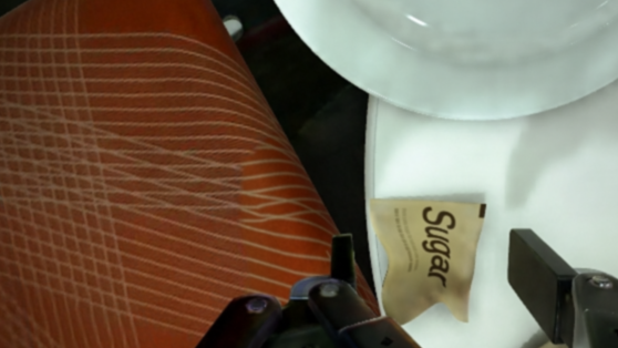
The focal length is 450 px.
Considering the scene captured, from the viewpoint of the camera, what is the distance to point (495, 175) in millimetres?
180

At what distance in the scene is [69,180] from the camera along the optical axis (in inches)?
18.79

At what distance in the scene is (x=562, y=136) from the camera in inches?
6.87

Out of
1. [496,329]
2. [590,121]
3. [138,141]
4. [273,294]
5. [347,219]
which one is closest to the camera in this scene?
[590,121]

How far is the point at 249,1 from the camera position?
0.88 metres

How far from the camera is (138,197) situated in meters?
0.47

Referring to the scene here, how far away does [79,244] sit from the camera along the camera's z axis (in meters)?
0.49

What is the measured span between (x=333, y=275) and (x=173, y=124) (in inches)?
14.21

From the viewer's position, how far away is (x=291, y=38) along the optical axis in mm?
887

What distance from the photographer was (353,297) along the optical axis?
114 mm

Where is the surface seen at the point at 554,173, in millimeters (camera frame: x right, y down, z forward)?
(101, 0, 178)

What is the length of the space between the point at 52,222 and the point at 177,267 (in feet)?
0.46

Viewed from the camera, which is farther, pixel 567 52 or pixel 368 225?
pixel 368 225

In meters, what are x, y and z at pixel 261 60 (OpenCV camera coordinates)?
(-0.095, -0.231, 0.902)

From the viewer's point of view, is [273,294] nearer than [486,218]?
No

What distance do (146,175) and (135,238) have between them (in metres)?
0.07

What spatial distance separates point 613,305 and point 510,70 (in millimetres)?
93
